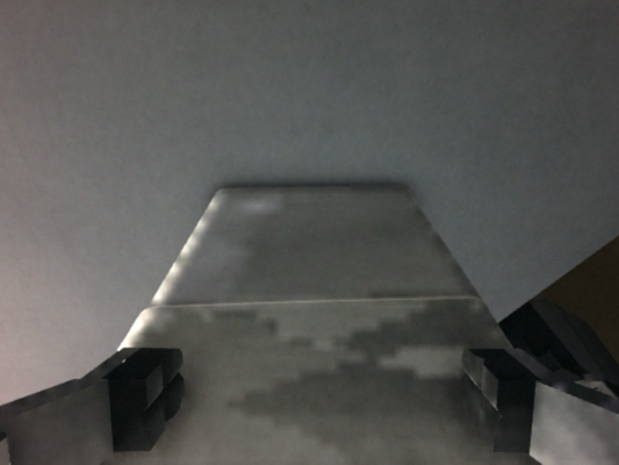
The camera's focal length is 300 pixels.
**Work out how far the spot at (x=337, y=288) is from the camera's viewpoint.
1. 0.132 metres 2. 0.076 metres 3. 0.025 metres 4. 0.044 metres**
1

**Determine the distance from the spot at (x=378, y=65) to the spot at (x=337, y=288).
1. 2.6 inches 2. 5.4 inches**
2

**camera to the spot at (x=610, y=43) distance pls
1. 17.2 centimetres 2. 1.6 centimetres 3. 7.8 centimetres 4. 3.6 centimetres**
1

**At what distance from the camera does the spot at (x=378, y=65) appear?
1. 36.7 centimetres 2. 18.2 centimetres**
2

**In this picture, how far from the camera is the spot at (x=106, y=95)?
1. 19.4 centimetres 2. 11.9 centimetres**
1

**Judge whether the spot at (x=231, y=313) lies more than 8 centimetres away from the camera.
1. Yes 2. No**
1

